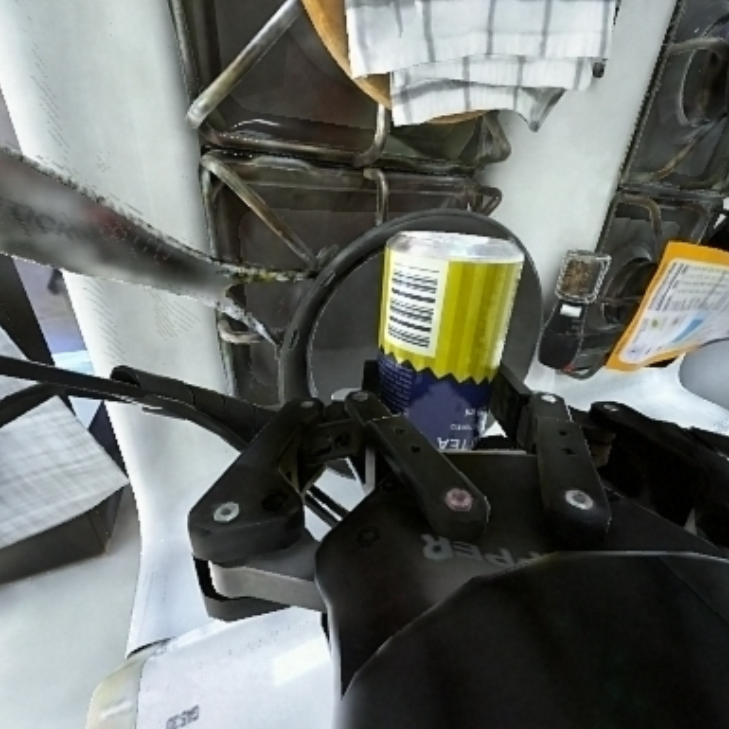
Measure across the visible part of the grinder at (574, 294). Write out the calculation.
Actual span ≈ 12.3 cm
Edge pixels: (550, 366), (589, 251)
Span in pixels = √((589 - 550)² + (366 - 251)²) = 121 px
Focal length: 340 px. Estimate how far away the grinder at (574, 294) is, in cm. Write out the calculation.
Depth = focal length · actual span / span in pixels = 340 · 12.3 / 121 = 34.6 cm
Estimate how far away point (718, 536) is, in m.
0.07
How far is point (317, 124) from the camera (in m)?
0.23
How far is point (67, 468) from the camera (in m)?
0.40
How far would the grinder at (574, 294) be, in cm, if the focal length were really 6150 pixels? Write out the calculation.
Depth = focal length · actual span / span in pixels = 6150 · 12.3 / 121 = 625.2 cm
